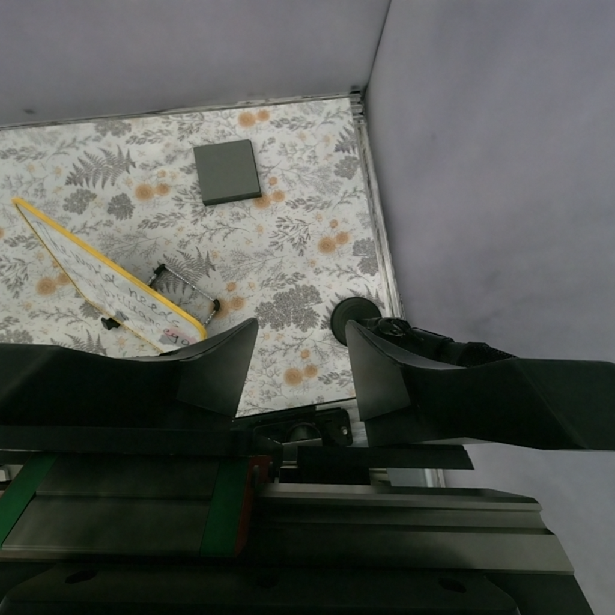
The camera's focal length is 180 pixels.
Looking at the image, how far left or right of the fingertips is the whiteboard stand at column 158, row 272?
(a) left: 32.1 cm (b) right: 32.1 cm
a
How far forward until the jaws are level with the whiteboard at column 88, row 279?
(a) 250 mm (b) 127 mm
b
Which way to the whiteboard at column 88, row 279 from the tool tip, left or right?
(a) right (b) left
b
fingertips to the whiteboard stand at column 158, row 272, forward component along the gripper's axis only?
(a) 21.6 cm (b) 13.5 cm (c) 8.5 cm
a
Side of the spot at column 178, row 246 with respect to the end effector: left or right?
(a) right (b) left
b
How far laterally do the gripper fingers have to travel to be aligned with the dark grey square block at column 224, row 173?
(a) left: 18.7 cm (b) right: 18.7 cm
a
